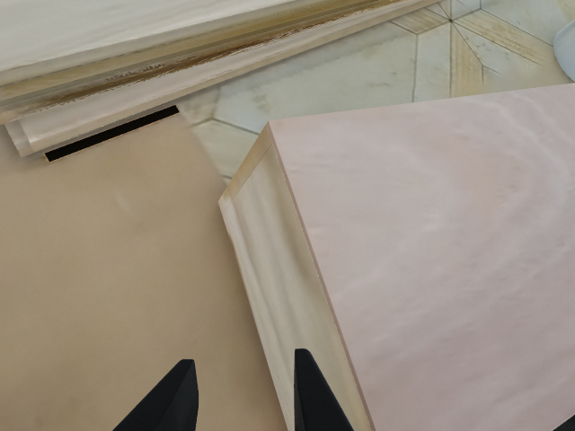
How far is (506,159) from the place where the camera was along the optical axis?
211mm

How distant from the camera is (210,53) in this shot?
0.249 meters

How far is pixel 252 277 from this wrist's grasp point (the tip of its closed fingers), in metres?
0.129

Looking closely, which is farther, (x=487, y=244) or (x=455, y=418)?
(x=487, y=244)

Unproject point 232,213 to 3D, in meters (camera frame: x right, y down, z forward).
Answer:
(-0.032, -0.001, 0.232)

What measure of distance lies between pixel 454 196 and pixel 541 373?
85 millimetres

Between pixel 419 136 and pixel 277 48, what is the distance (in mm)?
139

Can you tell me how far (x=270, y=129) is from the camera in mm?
164

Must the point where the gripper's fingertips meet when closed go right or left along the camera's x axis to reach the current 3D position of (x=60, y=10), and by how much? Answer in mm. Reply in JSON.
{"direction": "left", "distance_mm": 98}

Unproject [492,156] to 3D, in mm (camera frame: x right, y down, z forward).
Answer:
(106, -30, 208)

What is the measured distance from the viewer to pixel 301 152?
6.51 inches

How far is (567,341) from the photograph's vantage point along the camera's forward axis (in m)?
0.187

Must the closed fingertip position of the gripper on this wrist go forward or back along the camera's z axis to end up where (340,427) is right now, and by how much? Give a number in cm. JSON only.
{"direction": "back", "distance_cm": 3.4}

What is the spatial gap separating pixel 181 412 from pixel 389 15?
1.160 ft

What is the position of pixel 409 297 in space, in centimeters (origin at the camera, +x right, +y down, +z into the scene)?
(4.9, 3.3, 16.3)

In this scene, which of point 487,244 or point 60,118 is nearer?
point 487,244

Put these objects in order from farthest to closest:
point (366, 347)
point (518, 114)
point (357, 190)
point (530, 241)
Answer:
point (518, 114) > point (530, 241) > point (357, 190) > point (366, 347)

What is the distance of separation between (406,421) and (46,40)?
221 millimetres

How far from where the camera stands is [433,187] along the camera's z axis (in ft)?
0.611

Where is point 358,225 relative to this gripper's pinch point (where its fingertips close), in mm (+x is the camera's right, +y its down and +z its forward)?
(39, -33, 70)

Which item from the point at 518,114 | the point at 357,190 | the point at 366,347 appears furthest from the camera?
the point at 518,114

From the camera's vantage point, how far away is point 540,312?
0.611 feet

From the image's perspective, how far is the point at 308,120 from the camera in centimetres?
17.2

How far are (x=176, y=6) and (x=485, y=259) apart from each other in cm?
20.2

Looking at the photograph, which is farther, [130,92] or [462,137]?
[130,92]

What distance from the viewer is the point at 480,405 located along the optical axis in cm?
15.9
